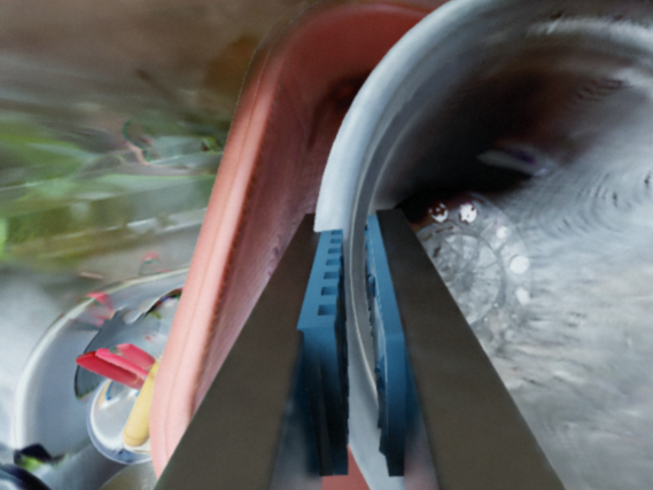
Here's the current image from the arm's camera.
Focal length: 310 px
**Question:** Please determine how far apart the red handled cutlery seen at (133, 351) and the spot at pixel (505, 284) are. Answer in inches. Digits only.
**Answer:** 11.4

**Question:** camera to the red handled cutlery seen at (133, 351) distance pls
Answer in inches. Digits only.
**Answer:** 11.0

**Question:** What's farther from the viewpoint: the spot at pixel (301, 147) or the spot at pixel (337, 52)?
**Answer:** spot at pixel (301, 147)

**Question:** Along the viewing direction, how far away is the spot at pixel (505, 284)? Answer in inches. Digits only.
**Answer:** 6.8

